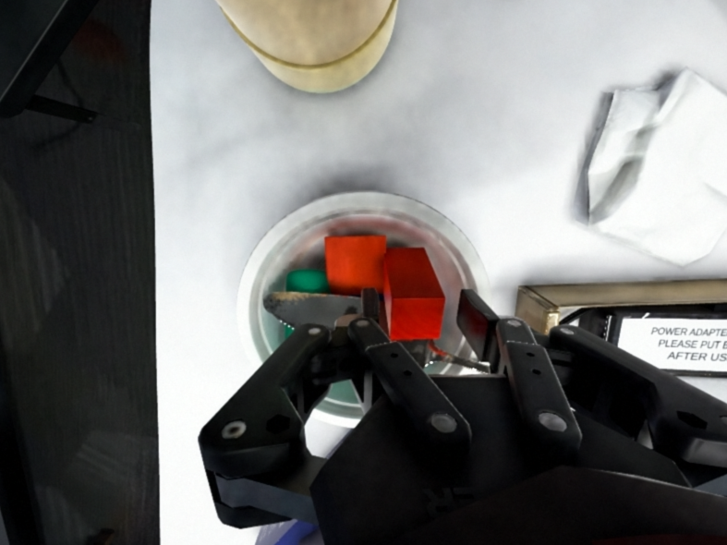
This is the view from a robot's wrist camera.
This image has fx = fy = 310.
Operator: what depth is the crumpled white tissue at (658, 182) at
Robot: 8.1 in
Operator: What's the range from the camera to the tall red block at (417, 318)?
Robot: 6.6 in
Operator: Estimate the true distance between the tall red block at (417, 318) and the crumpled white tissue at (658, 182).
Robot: 7.5 in
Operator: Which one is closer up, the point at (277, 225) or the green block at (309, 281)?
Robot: the point at (277, 225)
